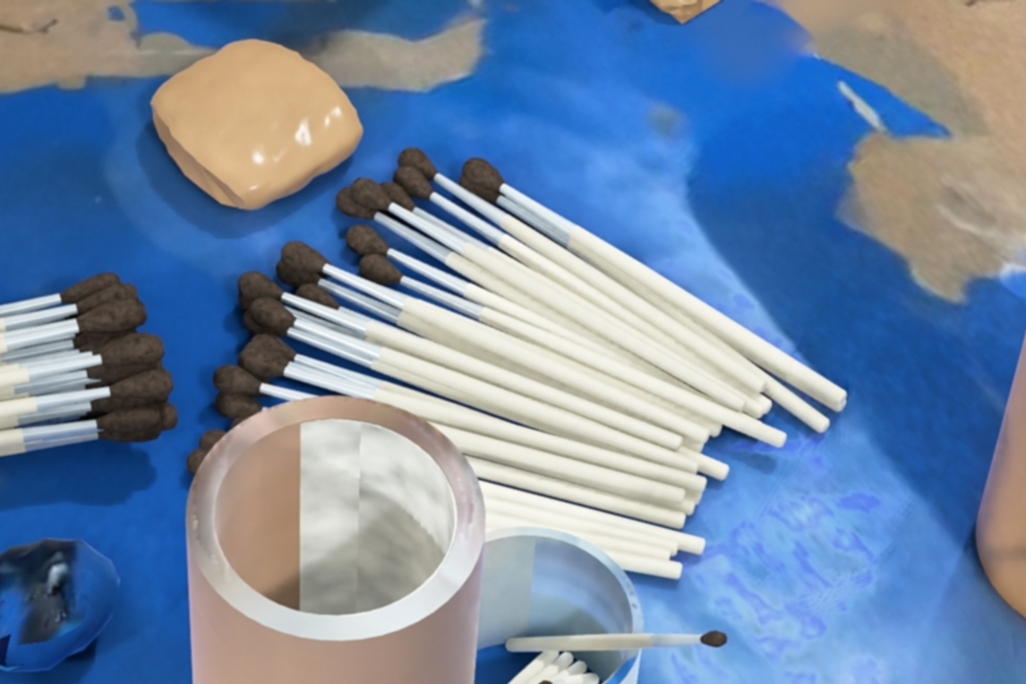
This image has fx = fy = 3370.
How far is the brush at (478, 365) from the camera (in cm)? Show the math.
Real size ~ 19.4 cm
Edges: (238, 280), (682, 437)
Size in pixels = sqrt((682 - 238)**2 + (437 - 280)**2) = 471 px
Distance = focal length * real size / size in pixels = 3370 * 19.4 / 471 = 138.8 cm
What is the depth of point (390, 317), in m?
1.39
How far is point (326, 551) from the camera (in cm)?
115.4
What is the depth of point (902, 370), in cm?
139.5
